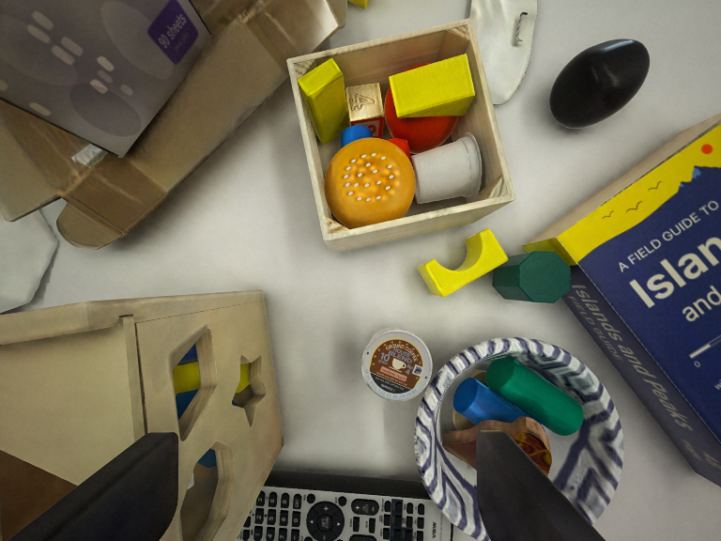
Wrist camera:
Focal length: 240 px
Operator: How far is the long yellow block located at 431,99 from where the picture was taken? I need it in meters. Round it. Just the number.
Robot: 0.17
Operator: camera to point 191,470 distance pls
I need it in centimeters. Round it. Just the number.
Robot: 11
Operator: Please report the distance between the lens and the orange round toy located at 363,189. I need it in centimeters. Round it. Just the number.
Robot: 18
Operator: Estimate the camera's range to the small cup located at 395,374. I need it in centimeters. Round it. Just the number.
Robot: 17
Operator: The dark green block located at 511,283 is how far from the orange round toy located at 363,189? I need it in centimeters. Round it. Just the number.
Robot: 13
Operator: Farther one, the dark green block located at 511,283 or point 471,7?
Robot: point 471,7
